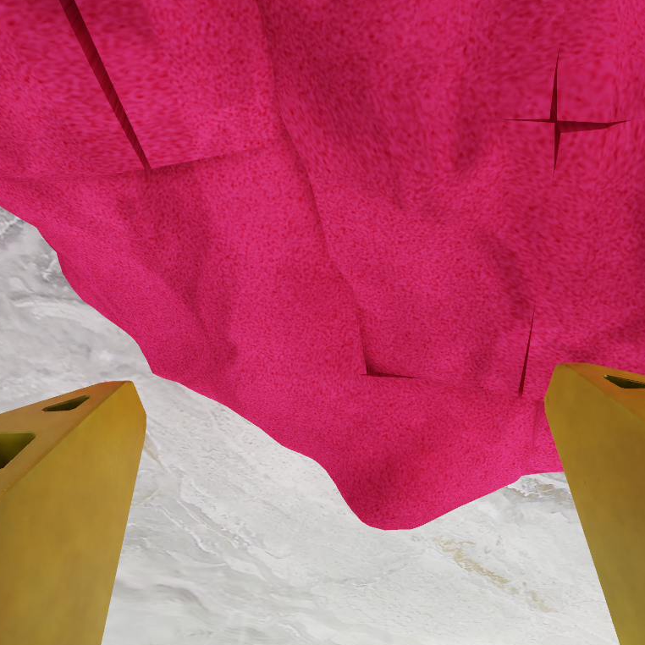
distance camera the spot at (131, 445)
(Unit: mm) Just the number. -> 94
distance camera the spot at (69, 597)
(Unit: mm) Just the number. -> 73
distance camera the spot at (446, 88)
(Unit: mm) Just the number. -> 83
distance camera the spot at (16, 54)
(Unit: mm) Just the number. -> 79
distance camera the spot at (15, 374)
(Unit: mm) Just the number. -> 232
